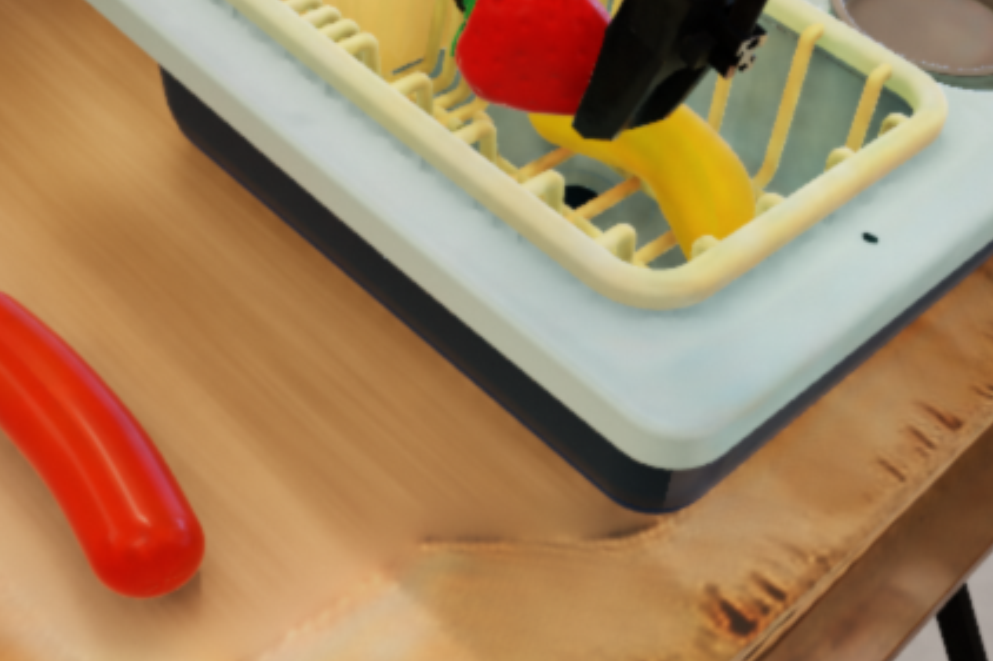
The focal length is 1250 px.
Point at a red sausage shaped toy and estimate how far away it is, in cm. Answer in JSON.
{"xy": [60, 410], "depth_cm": 31.6}
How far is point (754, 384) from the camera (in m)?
0.277
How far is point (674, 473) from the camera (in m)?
0.324
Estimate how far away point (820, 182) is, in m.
0.314
